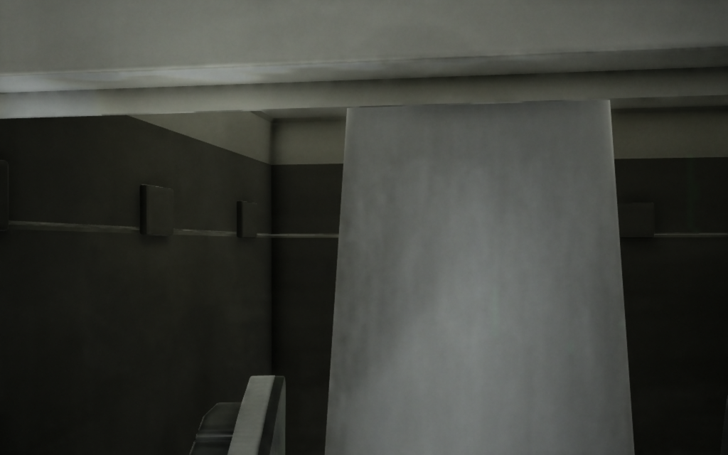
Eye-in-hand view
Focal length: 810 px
Where's the spot at pixel [137, 151] relative to the claw, left or right? left
how much distance between gripper fingers and the spot at pixel [38, 244] 120 millimeters
The spot at pixel [660, 218], relative to the gripper: left side or right side? right
fingertips to the spot at pixel [137, 151], forward component along the approach axis only? 108 millimeters
If we only count the gripper's forward direction, how far is the spot at pixel [660, 218] from the fingertips? 205 millimeters
